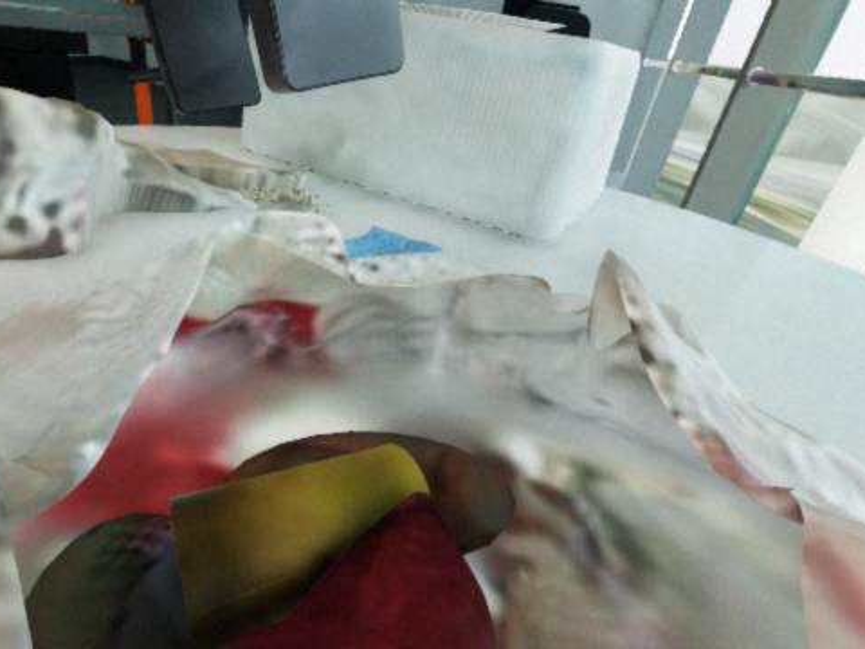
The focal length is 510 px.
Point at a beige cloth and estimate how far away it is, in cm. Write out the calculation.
Pixel: (35, 163)
Opposite edges: (68, 100), (68, 254)
Size in the image = 254 − 100 = 154 px
Real size ≈ 9.4 cm
Depth = focal length × real size / size in the image = 510 × 9.4 / 154 = 31.1 cm
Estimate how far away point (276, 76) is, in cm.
7.2
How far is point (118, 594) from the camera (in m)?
0.13
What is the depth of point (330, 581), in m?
0.11
